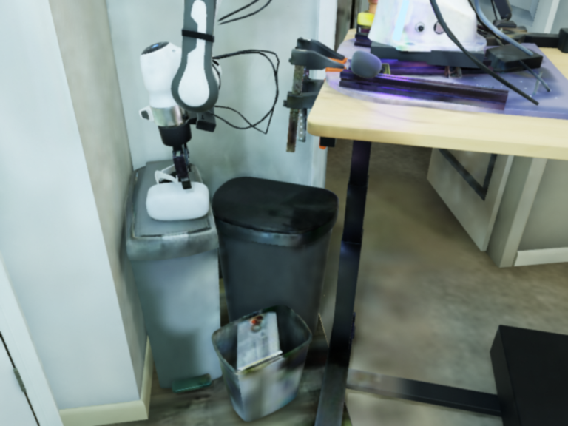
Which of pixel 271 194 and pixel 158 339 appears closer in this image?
pixel 158 339

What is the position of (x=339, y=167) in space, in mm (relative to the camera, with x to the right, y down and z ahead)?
(336, -277, 2945)

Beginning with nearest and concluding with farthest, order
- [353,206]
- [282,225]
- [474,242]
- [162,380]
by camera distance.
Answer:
[353,206]
[282,225]
[162,380]
[474,242]

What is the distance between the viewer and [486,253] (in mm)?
2224

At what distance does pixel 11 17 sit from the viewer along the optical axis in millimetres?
867

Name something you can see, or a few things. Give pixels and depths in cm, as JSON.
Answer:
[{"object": "white headset", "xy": [175, 205], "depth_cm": 126.8}, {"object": "small grey bin", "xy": [268, 395], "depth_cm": 144.1}]

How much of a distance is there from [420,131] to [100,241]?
789mm

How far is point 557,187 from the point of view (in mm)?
1961

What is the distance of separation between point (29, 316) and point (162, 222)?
40.2 cm

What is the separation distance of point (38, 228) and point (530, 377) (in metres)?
1.351

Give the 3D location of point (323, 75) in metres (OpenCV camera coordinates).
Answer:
(0.128, -0.443, 1.560)

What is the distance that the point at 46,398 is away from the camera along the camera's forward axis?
4.492ft

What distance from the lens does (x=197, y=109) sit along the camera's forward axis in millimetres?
1045

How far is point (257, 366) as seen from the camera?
4.356ft

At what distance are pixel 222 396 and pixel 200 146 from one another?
2.708 ft

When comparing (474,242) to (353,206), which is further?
(474,242)

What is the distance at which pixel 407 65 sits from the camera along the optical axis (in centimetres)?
89.4

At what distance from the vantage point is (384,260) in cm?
216.7
